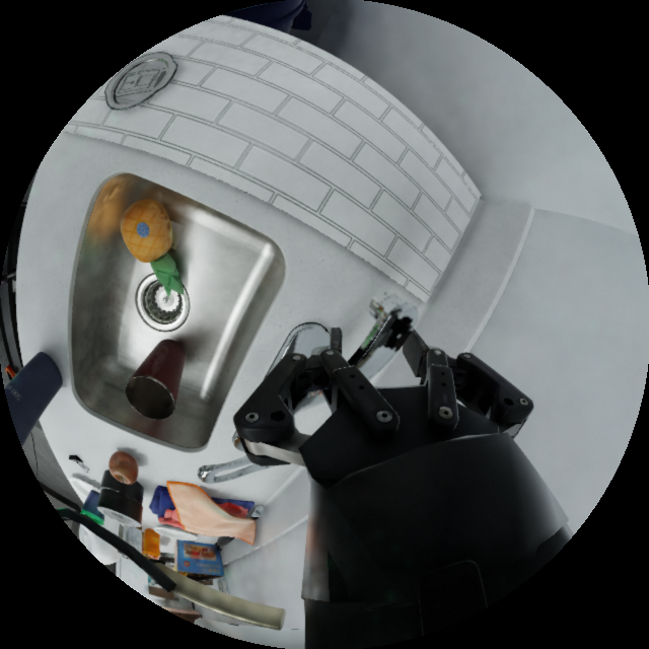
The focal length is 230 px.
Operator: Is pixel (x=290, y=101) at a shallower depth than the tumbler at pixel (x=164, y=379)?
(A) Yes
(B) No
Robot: A
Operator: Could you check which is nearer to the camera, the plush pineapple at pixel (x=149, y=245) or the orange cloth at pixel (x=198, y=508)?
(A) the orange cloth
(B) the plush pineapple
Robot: B
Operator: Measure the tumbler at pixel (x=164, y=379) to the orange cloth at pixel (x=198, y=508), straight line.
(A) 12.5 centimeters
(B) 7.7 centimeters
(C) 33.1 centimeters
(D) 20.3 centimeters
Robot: C
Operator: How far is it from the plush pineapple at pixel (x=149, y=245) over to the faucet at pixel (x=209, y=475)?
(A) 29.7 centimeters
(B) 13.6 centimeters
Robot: A
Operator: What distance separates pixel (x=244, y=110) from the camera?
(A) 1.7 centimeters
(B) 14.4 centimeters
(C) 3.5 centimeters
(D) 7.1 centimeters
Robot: B
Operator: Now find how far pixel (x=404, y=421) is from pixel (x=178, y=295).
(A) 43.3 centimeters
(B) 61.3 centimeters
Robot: A
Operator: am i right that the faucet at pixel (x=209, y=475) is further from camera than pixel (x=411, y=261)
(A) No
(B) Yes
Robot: A
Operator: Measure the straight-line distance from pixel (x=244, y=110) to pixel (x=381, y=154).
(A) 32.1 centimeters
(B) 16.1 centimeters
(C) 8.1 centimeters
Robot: B
